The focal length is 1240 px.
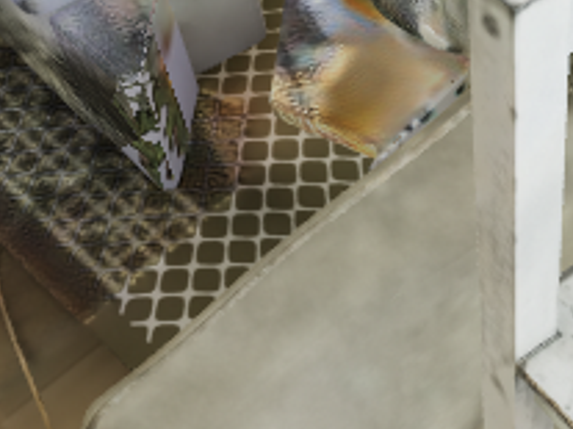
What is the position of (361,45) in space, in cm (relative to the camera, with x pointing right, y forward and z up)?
(6.1, 100.6, 13.7)

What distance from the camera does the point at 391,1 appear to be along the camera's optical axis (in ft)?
2.793

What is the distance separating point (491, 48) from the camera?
50.6cm

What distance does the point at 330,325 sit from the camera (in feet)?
2.701

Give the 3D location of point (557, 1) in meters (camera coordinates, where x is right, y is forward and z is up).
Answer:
(0.107, 0.489, 0.084)

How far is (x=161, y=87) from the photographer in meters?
1.554

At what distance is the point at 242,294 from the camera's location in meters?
0.824

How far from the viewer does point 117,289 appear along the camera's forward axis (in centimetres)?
153.8

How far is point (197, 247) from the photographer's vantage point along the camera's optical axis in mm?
1554

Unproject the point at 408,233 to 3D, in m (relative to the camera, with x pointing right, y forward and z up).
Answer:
(0.083, 0.845, -0.013)

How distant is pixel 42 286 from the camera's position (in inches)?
62.11

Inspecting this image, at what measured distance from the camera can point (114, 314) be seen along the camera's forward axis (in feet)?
4.973

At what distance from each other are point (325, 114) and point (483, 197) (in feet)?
1.289
